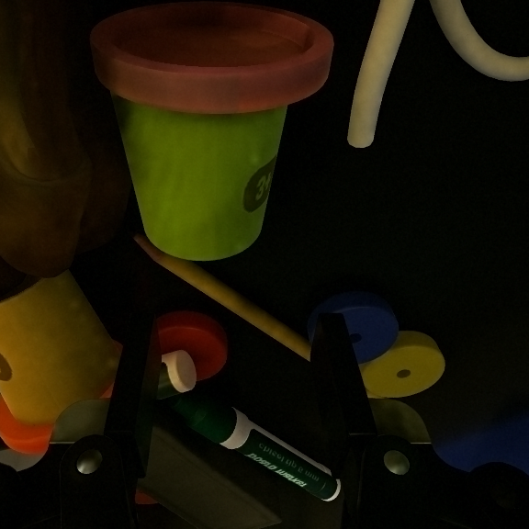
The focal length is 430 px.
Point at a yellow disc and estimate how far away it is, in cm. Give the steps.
Location: (412, 365)
Edges: (373, 393), (435, 341)
Size in the image = sqrt((435 - 373)^2 + (393 - 341)^2) = 81 px
Actual size: about 3.7 cm
Depth = focal length * actual size / size in the image = 430 * 3.7 / 81 = 19.6 cm
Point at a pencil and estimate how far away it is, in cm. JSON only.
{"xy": [293, 340], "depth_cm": 18.7}
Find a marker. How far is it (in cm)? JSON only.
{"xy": [290, 465], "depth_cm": 23.6}
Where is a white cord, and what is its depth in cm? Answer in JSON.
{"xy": [448, 21], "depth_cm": 11.3}
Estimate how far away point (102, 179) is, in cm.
13.2
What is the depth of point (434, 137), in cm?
13.9
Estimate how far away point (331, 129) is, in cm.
13.7
